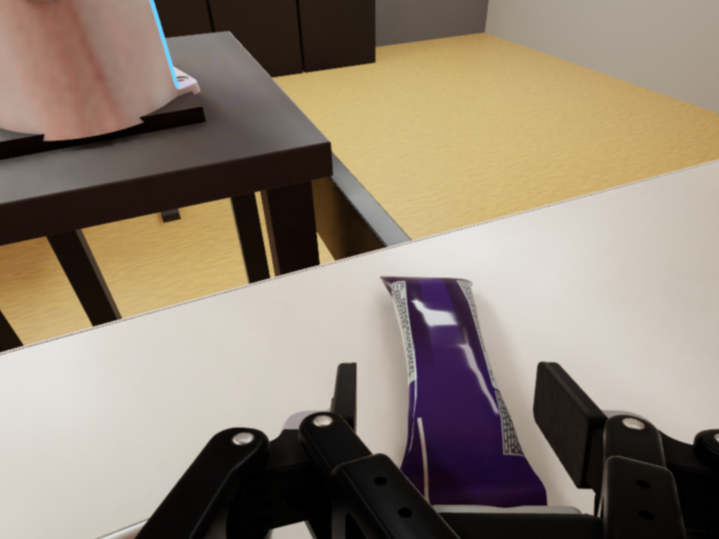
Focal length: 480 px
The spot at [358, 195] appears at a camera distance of 0.402 metres.
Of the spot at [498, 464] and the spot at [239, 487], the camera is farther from the spot at [498, 464].
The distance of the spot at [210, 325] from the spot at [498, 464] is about 0.152 metres.
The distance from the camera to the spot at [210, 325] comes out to 0.241 metres.
